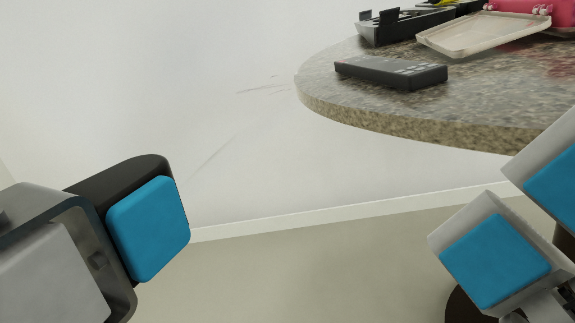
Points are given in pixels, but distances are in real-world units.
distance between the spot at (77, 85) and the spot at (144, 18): 37.5cm.
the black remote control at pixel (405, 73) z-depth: 29.5cm.
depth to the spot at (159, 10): 107.7cm.
